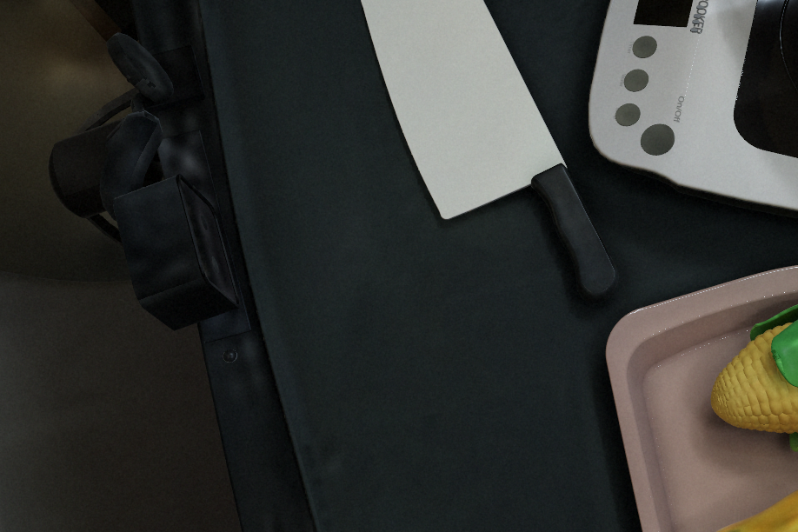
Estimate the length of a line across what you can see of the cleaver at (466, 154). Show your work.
Real size ≈ 5.2 cm
Edges: (421, 177), (542, 118)
Size in pixels = √((542 − 421)² + (177 − 118)²) = 135 px
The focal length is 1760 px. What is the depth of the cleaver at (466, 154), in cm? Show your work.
Depth = focal length × real size / size in pixels = 1760 × 5.2 / 135 = 67.8 cm
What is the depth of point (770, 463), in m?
0.640
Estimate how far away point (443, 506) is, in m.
0.636
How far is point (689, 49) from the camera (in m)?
0.666
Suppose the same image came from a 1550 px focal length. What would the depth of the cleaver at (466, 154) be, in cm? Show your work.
Depth = focal length × real size / size in pixels = 1550 × 5.2 / 135 = 59.7 cm
